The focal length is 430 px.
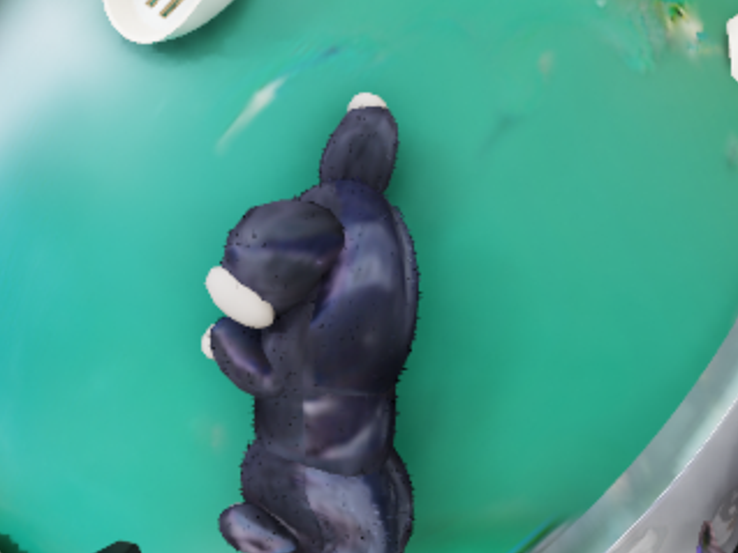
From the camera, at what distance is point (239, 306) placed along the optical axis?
0.306 ft

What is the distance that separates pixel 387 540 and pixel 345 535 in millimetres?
12

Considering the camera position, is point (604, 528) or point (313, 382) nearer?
point (313, 382)

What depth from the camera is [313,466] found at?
0.11 metres

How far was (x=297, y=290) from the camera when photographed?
9.6cm

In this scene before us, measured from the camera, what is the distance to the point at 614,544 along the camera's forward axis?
13.1 centimetres

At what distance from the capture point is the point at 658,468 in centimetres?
14.0

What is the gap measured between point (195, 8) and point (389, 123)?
0.08 meters

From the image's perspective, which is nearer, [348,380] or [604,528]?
[348,380]

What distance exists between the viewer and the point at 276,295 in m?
0.09

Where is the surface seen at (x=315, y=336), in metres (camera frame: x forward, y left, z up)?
(0.098, 0.012, -0.014)

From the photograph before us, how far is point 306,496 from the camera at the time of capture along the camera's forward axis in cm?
10.7

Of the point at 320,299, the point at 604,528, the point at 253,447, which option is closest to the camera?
the point at 320,299

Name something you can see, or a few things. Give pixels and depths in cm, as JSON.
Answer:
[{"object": "black toy animal", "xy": [338, 357], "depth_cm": 9.9}]

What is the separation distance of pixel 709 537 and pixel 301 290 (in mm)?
179

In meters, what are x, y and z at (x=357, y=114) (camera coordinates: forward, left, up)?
(0.116, 0.003, 0.046)

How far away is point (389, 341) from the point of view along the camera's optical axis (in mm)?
103

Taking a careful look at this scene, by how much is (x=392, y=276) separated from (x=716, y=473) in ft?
0.55
